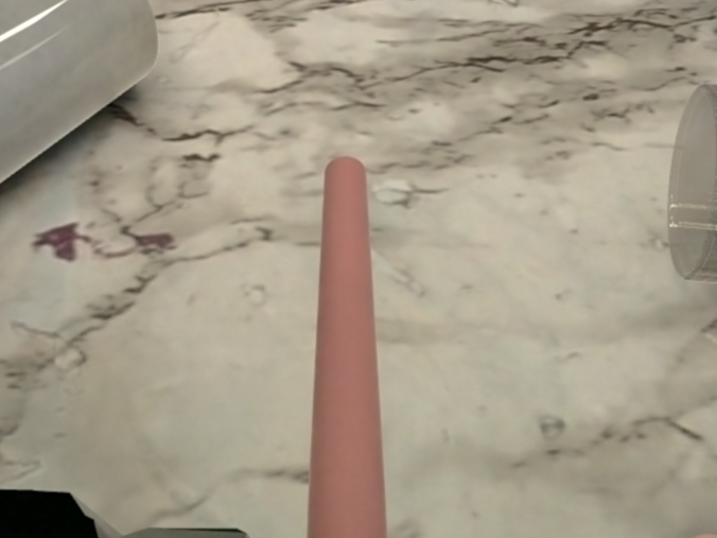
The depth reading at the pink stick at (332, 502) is 89 millimetres.
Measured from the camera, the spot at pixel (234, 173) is 210 millimetres away.
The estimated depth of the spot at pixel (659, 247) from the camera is 199 millimetres.
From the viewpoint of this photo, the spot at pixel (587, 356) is 183 millimetres away.
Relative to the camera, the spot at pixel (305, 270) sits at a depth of 194 millimetres.
